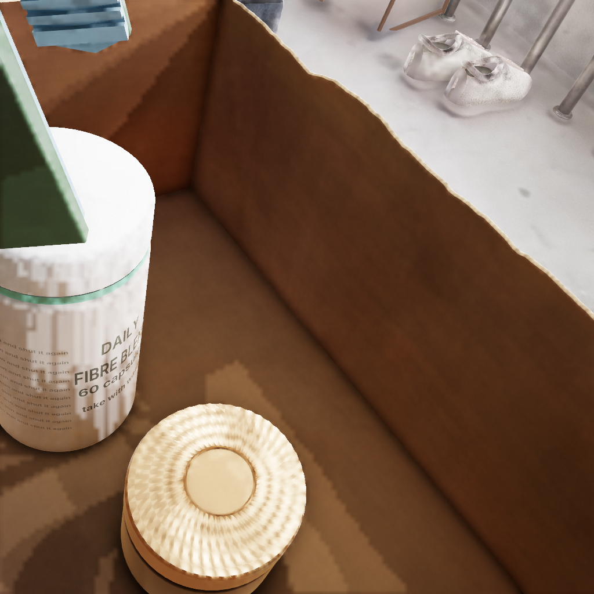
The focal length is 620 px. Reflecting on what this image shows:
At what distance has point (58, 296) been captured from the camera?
0.156 m

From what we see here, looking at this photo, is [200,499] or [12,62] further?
[200,499]

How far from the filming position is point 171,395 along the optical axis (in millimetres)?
248

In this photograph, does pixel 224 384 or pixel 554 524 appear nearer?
pixel 554 524

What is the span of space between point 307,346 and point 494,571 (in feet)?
0.382

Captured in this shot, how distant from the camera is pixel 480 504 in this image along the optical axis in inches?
9.24

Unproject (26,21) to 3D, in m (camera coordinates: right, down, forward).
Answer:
(-0.092, -0.093, 0.212)

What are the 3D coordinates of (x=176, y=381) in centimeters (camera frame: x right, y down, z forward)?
(-4.9, 3.4, 25.2)

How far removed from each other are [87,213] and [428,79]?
4.574ft

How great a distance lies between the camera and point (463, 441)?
0.231 m

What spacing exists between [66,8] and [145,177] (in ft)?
0.151

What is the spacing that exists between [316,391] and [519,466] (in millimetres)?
88

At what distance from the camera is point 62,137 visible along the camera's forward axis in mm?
172

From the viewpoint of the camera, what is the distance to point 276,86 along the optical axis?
246mm

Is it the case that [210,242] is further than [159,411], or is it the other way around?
[210,242]

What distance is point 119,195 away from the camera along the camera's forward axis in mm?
164

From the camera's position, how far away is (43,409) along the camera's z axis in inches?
7.77
